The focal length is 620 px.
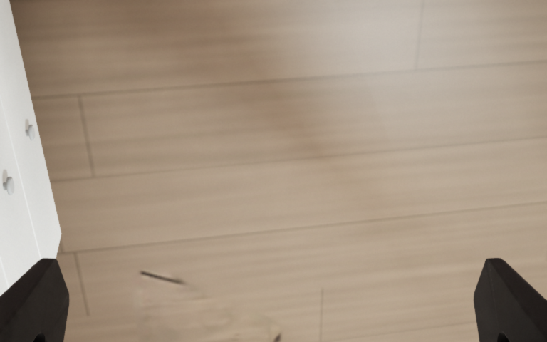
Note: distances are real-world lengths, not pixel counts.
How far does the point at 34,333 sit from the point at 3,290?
2.732 ft

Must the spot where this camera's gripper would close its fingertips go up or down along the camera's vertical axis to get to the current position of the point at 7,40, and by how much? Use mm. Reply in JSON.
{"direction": "up", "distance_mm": 235}

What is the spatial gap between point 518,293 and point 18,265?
952 millimetres

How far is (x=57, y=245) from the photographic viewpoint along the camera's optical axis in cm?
123.0

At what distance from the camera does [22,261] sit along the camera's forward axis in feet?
3.198

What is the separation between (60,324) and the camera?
0.130 m

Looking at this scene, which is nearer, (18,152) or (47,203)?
(18,152)

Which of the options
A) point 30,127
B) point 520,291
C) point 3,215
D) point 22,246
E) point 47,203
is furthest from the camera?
point 47,203

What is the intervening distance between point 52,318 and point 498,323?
3.52 inches

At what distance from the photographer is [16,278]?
0.932m

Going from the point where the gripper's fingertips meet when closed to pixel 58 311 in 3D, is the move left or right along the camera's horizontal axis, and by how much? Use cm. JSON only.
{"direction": "left", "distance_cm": 4.5}

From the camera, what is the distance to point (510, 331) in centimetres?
11.5

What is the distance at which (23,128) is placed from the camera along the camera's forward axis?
1.052 meters

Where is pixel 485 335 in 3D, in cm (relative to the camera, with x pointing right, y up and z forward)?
(4.4, -3.4, 12.8)

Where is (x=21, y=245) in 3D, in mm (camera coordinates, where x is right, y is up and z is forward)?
(-400, -118, 979)

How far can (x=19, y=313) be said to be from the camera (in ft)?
0.359

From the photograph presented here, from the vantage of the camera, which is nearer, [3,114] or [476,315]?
[476,315]

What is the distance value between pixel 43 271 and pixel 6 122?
0.924 m

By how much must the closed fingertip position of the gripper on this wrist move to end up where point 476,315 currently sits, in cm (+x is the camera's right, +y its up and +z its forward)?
(4.5, -0.9, 0.1)

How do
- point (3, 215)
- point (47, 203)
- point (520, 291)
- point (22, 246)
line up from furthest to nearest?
point (47, 203)
point (22, 246)
point (3, 215)
point (520, 291)

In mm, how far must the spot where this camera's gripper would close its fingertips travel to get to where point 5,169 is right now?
893

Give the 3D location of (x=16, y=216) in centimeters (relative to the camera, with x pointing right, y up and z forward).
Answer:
(-40.2, -7.1, 96.2)

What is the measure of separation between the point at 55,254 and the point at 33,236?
0.514ft

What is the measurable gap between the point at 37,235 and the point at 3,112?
0.245 m

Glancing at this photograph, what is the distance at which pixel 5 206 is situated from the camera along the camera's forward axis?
91.2cm

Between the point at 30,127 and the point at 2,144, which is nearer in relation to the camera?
the point at 2,144

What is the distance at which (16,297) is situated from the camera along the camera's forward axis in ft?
0.369
